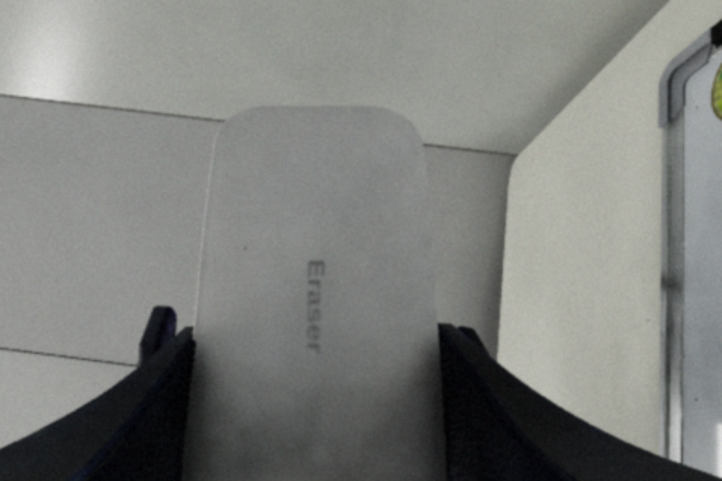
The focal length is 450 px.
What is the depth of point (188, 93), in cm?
61.6
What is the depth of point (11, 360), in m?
0.746
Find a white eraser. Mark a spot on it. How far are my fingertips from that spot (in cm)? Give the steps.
Where the fingertips would meet: at (318, 354), depth ≈ 12.3 cm
White eraser: at (295, 254), depth ≈ 11.3 cm
Forward = object depth - fingertip depth = 11.3 - 12.3 = -1.0 cm
Right of the fingertips ≈ -0.6 cm
Down from the fingertips ≈ -2.6 cm
Distance = sqrt(forward^2 + right^2 + down^2) = sqrt((-1.0)^2 + (-0.6)^2 + (-2.6)^2) = 2.8 cm
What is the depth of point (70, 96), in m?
0.666
